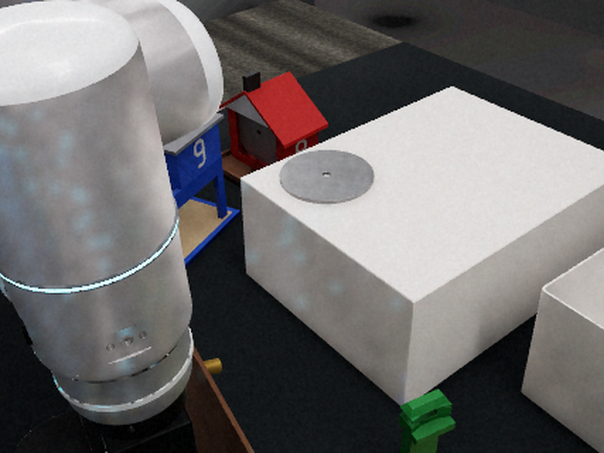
deeper object, the point at (367, 356) vs the point at (299, 123): the point at (299, 123)
camera distance the point at (402, 323) minus the point at (17, 152): 378 millimeters
estimated depth of the white box at pixel (505, 187): 800 millimeters
depth reading for the point at (184, 416): 468 millimeters
